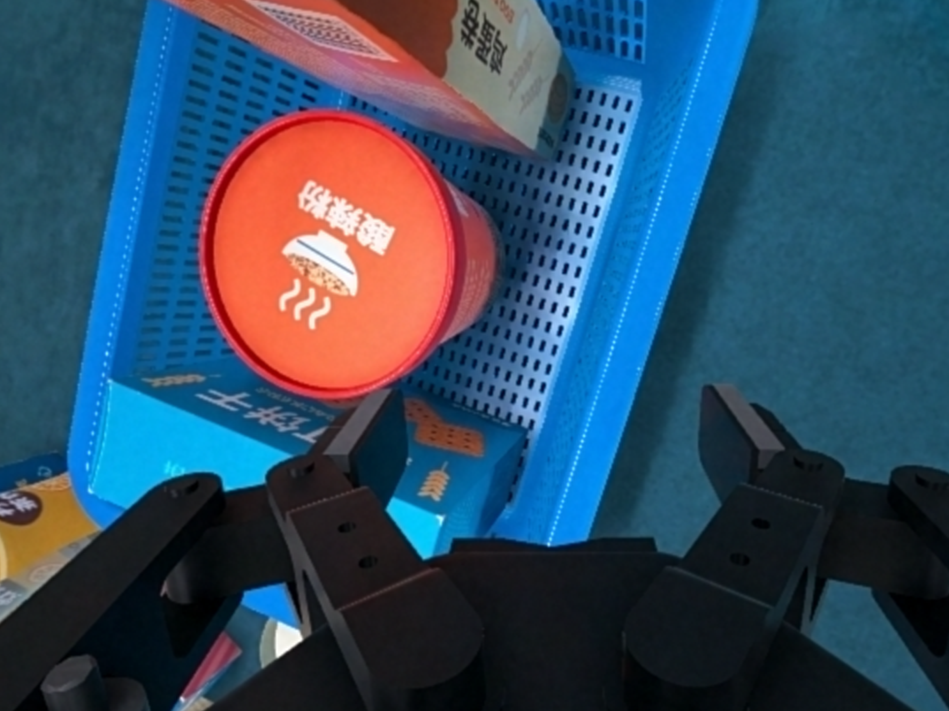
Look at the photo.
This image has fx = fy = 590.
Question: pointing line of jaws within 51 millimetres of pixel 382,372
(yes/no)
Answer: no

Question: What translation, sideways and vertical only, points the jaws at the orange box at pixel 417,9?
Answer: Move 37 millimetres left and 104 millimetres up to align with the orange box at pixel 417,9.

Question: Forward distance along the approach axis, fingertips to pixel 329,379?
Answer: Around 91 millimetres forward.

Question: What is the lateral distance, with direction, from the gripper tips to pixel 329,379?
Answer: Something like 95 millimetres left.

Question: how far is pixel 439,177 off the gripper centerline, left or right?
Answer: Just about 45 millimetres left.

Question: Compute the distance along the gripper's forward axis from the finger tips to the orange box at pixel 417,9.
Answer: It's 35 millimetres.

